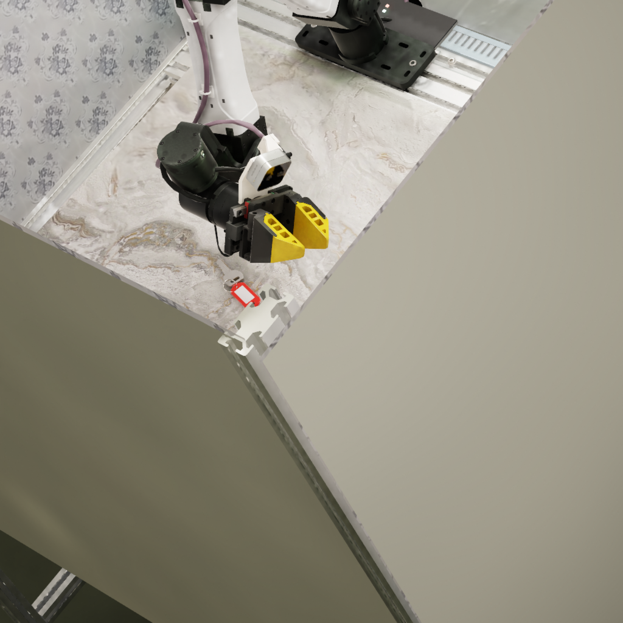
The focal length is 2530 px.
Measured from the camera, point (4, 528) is 10 feet away.
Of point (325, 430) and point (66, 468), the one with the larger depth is point (66, 468).
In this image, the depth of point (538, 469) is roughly 7 feet.
